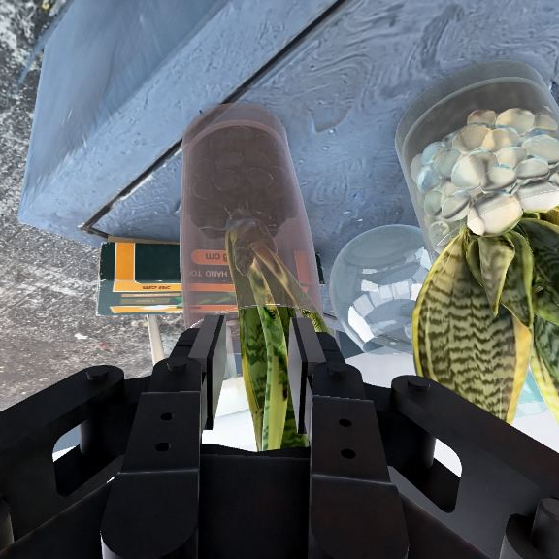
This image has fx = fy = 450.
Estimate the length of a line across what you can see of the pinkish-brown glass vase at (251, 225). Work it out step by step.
True size: about 10.0 cm
Edges: (179, 235), (307, 219)
Apparent size = sqrt((307 - 179)^2 + (235 - 219)^2) = 129 px
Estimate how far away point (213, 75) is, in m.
0.363
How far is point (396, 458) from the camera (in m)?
0.107
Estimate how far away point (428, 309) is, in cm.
36.0
